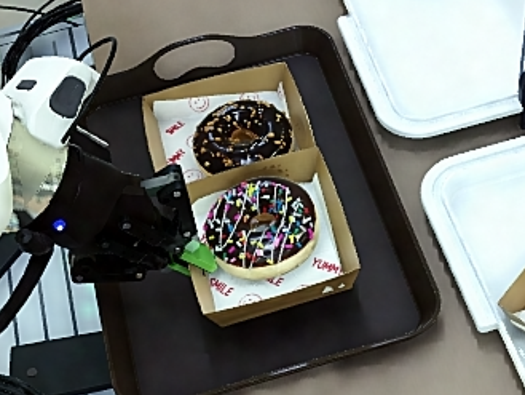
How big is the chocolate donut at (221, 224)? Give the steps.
Actual size ≈ 9.4 cm
Edge pixels: (212, 253), (314, 202)
Apparent size = √((314 − 212)² + (253 − 202)²) = 114 px
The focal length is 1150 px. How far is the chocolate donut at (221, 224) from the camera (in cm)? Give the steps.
Depth = focal length × actual size ÷ apparent size = 1150 × 9.4 ÷ 114 = 94.8 cm
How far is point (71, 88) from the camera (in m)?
0.809
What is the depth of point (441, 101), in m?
1.101
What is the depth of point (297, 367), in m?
0.894
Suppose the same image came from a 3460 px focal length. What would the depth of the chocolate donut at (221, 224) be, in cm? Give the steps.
Depth = focal length × actual size ÷ apparent size = 3460 × 9.4 ÷ 114 = 285.3 cm
